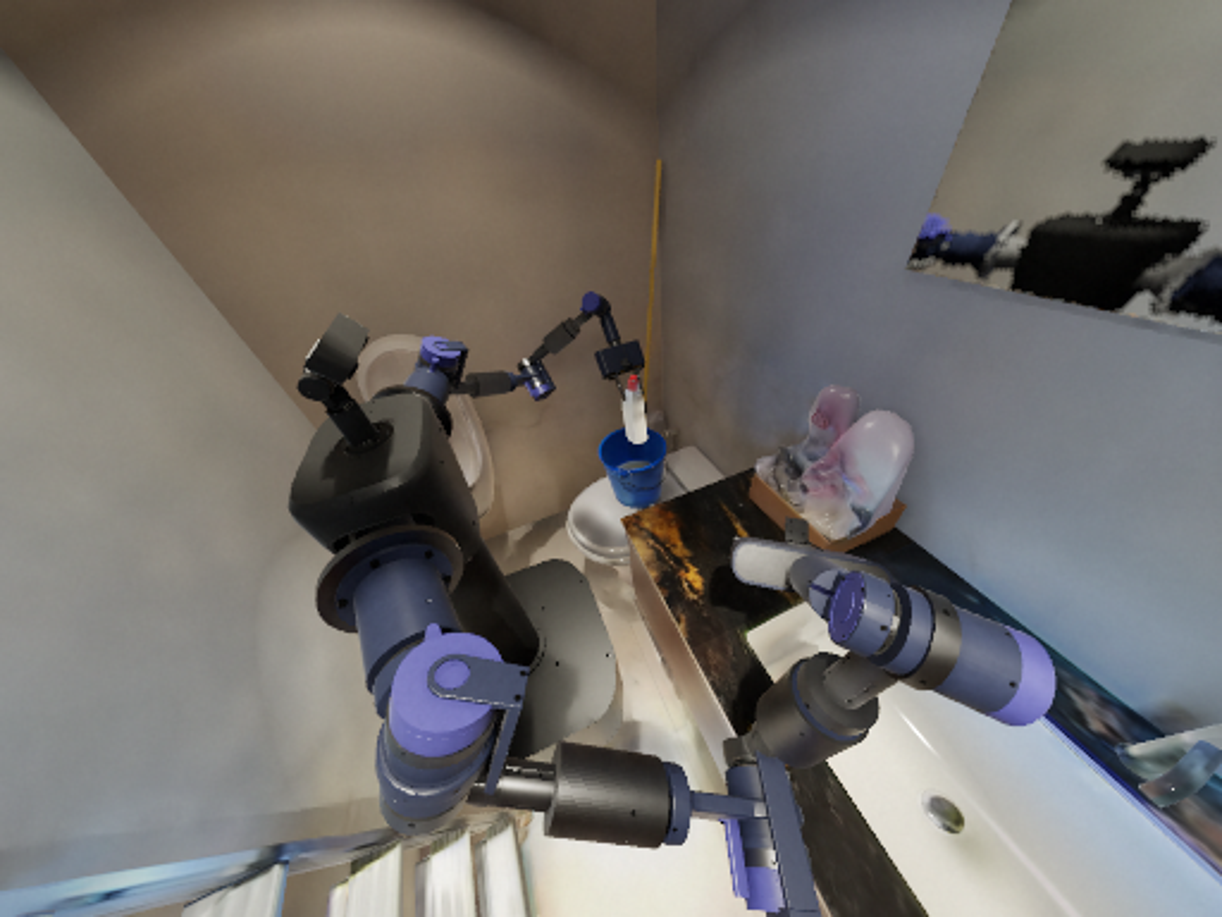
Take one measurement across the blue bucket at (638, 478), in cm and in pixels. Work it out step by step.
Physical size ≈ 21.4 cm
Edge pixels: (606, 468), (662, 468)
Size in the image = 662 - 606 = 56 px
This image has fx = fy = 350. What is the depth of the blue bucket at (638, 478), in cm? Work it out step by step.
Distance = focal length × physical size / size in the image = 350 × 21.4 / 56 = 133.7 cm
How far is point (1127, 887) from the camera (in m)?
0.48
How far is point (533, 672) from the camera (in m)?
1.10
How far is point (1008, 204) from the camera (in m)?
0.50
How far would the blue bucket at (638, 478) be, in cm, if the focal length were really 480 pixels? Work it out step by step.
Distance = focal length × physical size / size in the image = 480 × 21.4 / 56 = 183.4 cm
